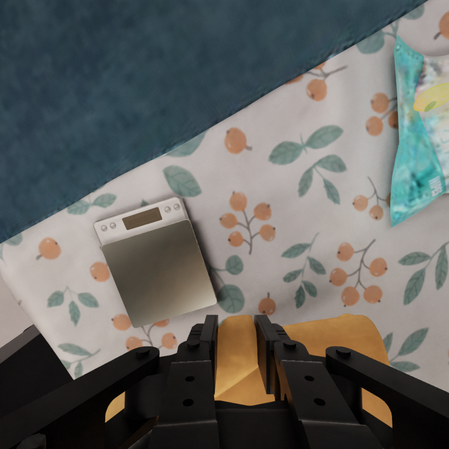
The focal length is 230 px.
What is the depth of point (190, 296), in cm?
25.1
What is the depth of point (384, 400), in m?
0.07
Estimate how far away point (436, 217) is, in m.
0.26
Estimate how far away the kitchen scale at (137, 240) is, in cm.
25.0
